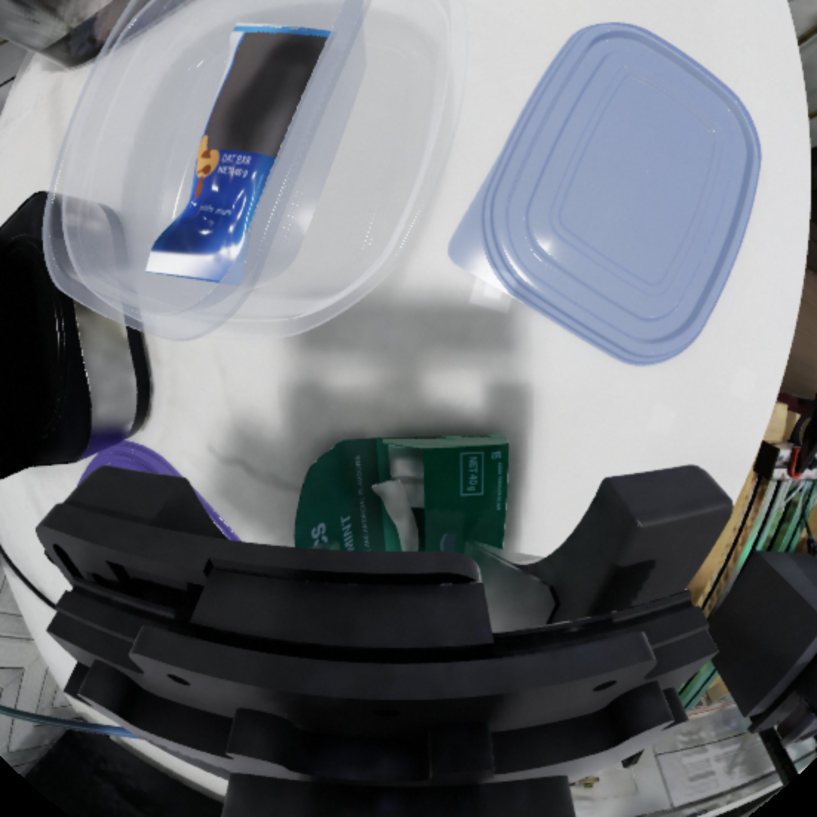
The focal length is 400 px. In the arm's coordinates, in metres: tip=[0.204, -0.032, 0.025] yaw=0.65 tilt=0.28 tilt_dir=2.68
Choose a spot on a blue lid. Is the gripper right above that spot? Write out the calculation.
Blue lid: at (580, 169)
Where the gripper would land: (406, 530)
Error right in the picture ≈ 0.072 m
Error up in the picture ≈ 0.155 m
Picture right, in the arm's axes = (cos(yaw), sin(yaw)) = (cos(0.65), sin(0.65)) = (0.796, 0.605)
Picture up, in the arm's axes = (-sin(yaw), cos(yaw)) = (-0.605, 0.796)
Move = error right * picture right + error up * picture up = 0.072 * (0.796, 0.605) + 0.155 * (-0.605, 0.796) = (-0.036, 0.167) m
New position = tip + move = (0.204, -0.032) + (-0.036, 0.167) = (0.168, 0.135) m
Distance to move = sqrt((-0.036)^2 + 0.167^2) = 0.171 m
Lined up (within 0.02 m)? 0.171 >= 0.02, so no
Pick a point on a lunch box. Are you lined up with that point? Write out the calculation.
Lunch box: at (107, 137)
Where the gripper would land: (406, 530)
Error right in the picture ≈ -0.119 m
Error up in the picture ≈ 0.174 m
Picture right, in the arm's axes = (cos(yaw), sin(yaw)) = (cos(0.65), sin(0.65)) = (0.796, 0.605)
Picture up, in the arm's axes = (-sin(yaw), cos(yaw)) = (-0.605, 0.796)
Move = error right * picture right + error up * picture up = -0.119 * (0.796, 0.605) + 0.174 * (-0.605, 0.796) = (-0.200, 0.067) m
New position = tip + move = (0.204, -0.032) + (-0.200, 0.067) = (0.004, 0.035) m
Distance to move = sqrt((-0.200)^2 + 0.067^2) = 0.211 m
Lined up (within 0.02 m)? 0.211 >= 0.02, so no
